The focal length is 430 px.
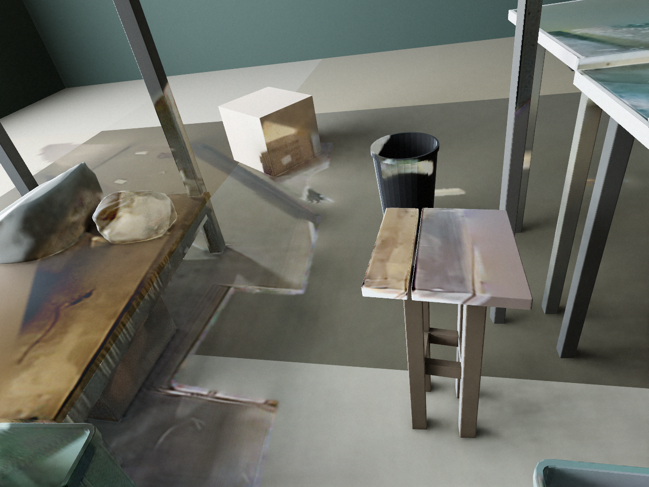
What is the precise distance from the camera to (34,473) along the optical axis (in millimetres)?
1078

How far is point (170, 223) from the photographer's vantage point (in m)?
1.673

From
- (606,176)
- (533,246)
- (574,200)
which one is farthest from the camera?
(533,246)

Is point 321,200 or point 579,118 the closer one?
point 579,118

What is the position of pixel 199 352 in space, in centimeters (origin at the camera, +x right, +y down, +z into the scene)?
(-44.6, 39.0, 154.3)

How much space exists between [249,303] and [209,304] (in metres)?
0.169

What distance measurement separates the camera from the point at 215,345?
1.561 meters

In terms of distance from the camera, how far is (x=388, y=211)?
103.7 cm

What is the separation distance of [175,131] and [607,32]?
4.682ft

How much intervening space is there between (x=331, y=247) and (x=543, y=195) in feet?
3.351

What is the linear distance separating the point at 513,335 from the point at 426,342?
46.1 cm

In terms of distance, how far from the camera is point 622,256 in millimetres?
1605

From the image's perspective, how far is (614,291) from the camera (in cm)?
147.4

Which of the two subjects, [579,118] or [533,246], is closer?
[579,118]

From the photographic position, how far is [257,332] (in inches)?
62.18

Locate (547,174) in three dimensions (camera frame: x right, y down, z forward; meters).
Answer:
(1.112, -0.345, 2.155)

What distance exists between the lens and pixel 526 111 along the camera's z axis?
102.6 centimetres
